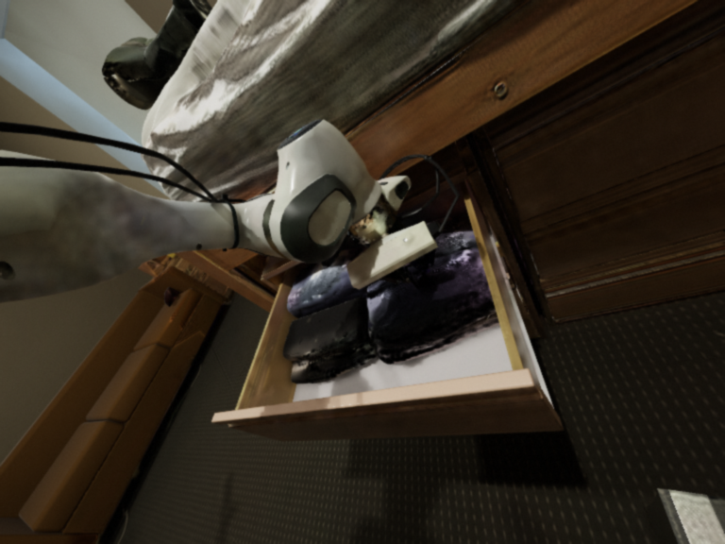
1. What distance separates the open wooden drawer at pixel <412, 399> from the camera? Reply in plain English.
Estimated at 33.7 cm.
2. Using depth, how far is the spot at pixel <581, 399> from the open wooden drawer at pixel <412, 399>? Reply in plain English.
About 78.1 cm.
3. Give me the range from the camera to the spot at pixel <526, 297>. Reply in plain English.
Its depth is about 78.3 cm.
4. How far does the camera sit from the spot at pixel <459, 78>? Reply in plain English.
The camera is 38.1 cm from the spot at pixel <459, 78>.
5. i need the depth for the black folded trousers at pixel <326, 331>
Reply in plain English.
Roughly 67.2 cm from the viewpoint.
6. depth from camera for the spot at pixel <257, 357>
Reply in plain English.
Roughly 68.1 cm from the viewpoint.
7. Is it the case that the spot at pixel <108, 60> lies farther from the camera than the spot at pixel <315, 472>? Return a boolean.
False
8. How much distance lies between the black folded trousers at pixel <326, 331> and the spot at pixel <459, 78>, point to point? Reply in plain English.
56.4 cm or so.
